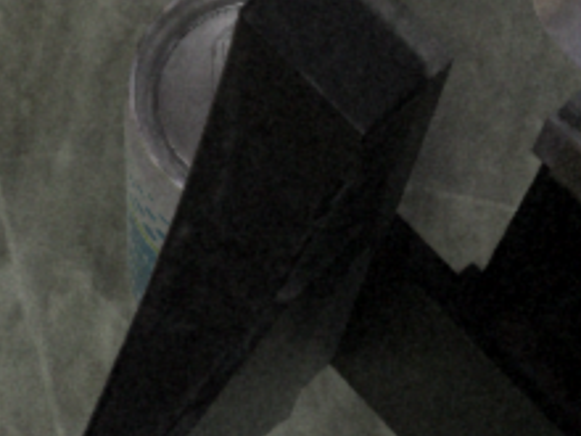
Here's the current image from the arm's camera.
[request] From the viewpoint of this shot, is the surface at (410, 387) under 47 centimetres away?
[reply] Yep
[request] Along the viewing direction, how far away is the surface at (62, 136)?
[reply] 50.1 centimetres
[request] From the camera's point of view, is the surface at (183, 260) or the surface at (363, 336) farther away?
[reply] The surface at (363, 336)
